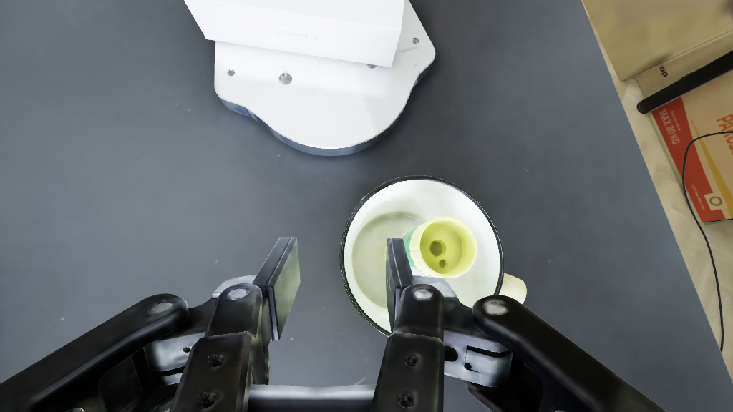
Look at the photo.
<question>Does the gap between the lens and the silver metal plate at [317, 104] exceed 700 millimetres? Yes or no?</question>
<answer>no</answer>
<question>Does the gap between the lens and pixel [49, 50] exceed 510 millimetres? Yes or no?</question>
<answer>no</answer>
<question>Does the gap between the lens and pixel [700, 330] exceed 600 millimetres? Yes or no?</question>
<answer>no</answer>
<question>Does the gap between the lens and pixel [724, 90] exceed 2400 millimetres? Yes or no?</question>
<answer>no</answer>
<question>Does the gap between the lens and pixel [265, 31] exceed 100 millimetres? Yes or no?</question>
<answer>yes</answer>
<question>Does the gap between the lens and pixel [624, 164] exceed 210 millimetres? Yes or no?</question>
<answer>yes</answer>
